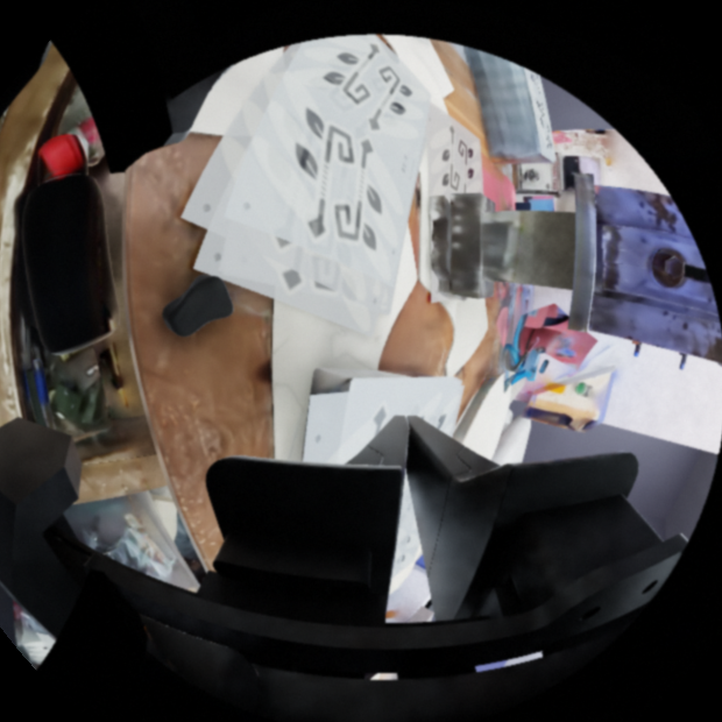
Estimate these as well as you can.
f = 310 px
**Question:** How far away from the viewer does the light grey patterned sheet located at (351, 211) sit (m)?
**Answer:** 0.182 metres.

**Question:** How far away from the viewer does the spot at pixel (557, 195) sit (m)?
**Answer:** 0.524 metres.

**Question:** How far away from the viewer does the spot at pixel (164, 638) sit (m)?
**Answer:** 0.012 metres.

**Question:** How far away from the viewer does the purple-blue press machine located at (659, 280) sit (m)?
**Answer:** 0.148 metres.

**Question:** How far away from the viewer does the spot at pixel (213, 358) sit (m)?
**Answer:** 0.147 metres.

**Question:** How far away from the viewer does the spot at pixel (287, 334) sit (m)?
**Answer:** 0.175 metres.

